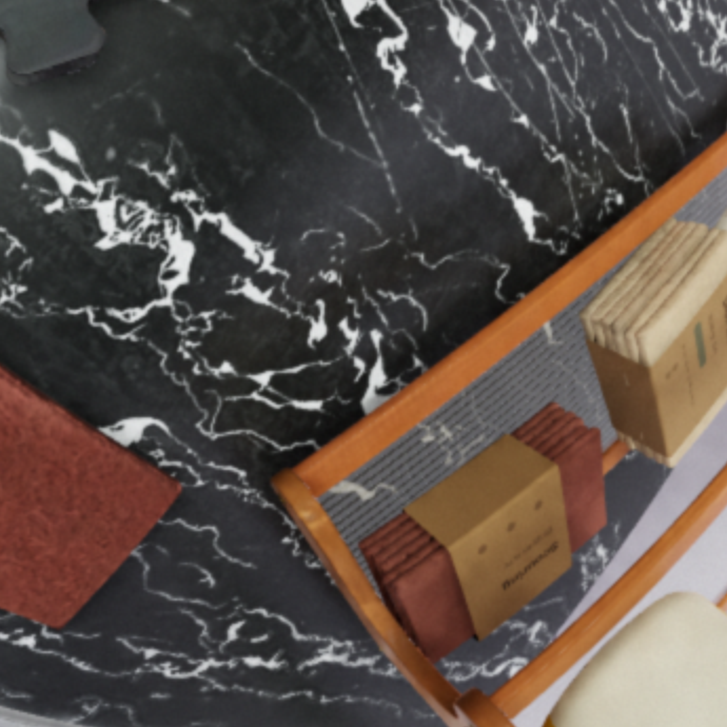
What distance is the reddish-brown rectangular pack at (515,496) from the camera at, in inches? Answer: 14.3 inches.
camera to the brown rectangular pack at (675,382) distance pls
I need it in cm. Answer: 39.6 centimetres.
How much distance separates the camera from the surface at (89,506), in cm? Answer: 28.8 centimetres.
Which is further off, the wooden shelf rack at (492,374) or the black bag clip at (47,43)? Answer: The wooden shelf rack.
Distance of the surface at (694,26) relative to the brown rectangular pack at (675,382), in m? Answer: 0.240 metres.
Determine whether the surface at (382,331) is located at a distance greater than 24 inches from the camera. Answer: No.
